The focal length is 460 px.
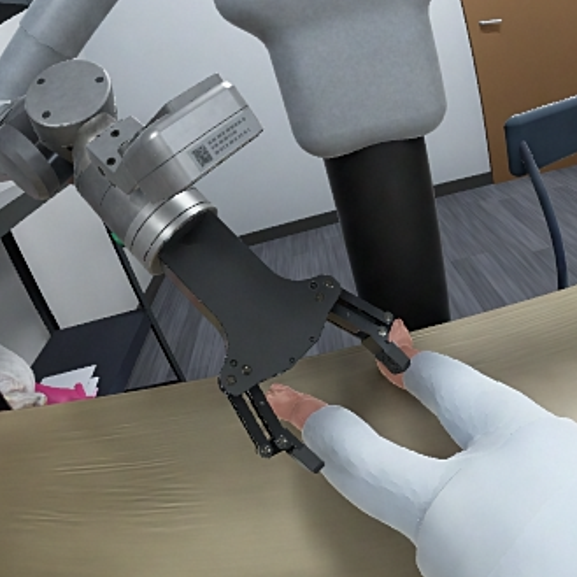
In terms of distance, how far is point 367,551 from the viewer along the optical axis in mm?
316

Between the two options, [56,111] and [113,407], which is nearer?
[56,111]

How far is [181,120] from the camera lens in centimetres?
13.9

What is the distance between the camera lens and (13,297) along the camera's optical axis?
4.647 feet

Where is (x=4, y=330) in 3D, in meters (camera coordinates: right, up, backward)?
(-0.945, -0.148, -1.334)

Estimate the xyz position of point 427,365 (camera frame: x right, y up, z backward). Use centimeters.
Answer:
(12.5, -7.0, -40.1)

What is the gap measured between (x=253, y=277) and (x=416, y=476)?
15.9 cm

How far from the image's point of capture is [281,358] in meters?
0.249

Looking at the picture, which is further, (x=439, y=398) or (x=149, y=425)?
(x=149, y=425)

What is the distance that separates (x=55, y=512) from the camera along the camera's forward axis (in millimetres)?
423

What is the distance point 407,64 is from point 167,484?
0.495 meters

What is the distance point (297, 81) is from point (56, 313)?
156.4 centimetres

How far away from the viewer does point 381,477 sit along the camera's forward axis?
28.5 cm

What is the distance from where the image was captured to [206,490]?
0.414m

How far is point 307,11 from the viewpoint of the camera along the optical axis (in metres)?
0.391

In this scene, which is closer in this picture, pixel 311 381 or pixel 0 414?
pixel 311 381

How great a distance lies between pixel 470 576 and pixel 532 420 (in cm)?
11.6
